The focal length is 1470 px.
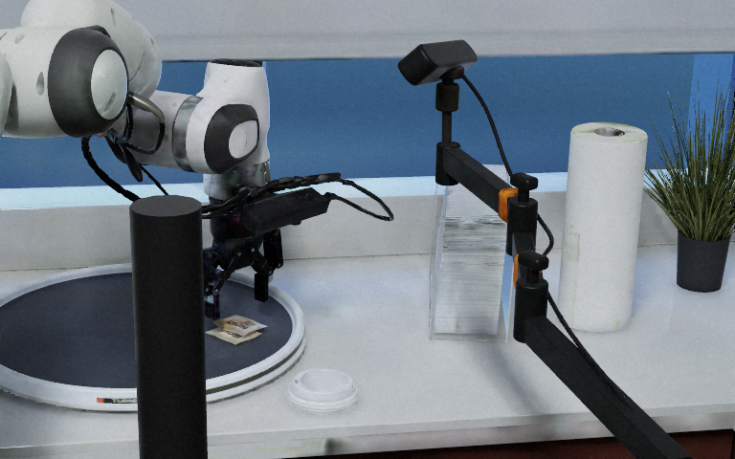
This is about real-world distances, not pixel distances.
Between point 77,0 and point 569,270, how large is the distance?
871 mm

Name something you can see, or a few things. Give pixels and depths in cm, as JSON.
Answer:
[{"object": "green potted plant", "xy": [707, 243], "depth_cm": 221.5}, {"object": "sugar packet", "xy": [213, 332], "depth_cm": 199.3}, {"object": "white paper towel roll", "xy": [612, 267], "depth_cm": 205.7}, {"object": "clear towel holder", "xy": [463, 267], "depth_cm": 201.0}, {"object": "cup lid", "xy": [317, 391], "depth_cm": 181.7}]

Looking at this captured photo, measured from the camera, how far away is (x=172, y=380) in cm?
72.4

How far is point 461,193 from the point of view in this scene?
6.884 ft

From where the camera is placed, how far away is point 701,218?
2.216 meters

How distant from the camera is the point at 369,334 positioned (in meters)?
2.059

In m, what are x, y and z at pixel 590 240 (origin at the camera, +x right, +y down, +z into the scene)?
(0.311, 0.015, 2.046)

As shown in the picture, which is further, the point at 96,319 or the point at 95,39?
the point at 96,319

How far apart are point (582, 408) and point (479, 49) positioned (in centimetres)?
72.9

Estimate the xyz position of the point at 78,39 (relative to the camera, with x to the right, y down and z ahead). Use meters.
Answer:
(-0.277, -0.182, 1.406)

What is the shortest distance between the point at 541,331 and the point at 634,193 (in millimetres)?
859

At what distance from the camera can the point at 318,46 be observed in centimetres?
230.9

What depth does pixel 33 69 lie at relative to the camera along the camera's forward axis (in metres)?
1.399

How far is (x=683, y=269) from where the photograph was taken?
2.250 m

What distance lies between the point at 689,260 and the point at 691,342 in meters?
0.211

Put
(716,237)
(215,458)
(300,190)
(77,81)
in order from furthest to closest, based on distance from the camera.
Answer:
1. (716,237)
2. (300,190)
3. (215,458)
4. (77,81)

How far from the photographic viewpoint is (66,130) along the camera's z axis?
1.421 m

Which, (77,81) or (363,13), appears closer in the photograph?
(77,81)
